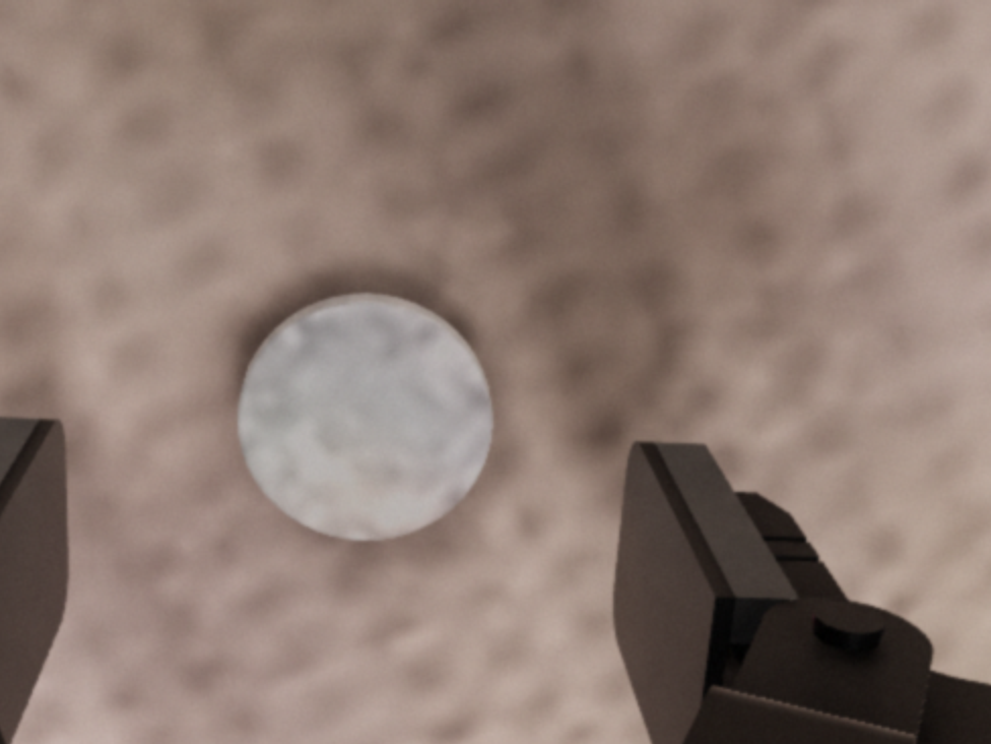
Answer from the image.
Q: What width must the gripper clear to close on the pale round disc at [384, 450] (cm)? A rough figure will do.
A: 3cm
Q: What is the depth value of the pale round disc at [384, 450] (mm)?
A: 167mm
